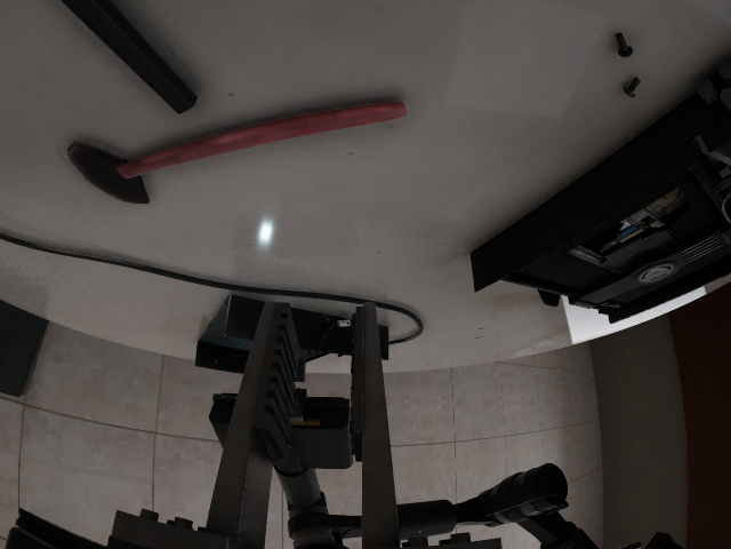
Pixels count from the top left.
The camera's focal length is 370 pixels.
**Question:** If I wanted my jaws lined up with the black handled knife, how far would I slide sideways? Give it in cm. Return JSON. Use signs: + is right.
**Answer:** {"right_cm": -6.5}

**Question:** Tool tip moves 20 cm along its heading. Still short of the black power cord near (117, 263) afterwards? Return JSON.
**Answer:** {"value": false}

**Question:** Sideways adjustment for the black power cord near (117, 263)? Give it in cm. Return JSON. Positive means right.
**Answer:** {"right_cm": -18.8}

**Question:** What advance is still needed to bring the fingertips level with the black handled knife? Give it in cm. Return JSON.
**Answer:** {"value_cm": 5.6}

**Question:** How far apart are the jaw tips and point (304, 247)? Give it in cm. Return JSON.
**Answer:** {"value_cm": 14.0}

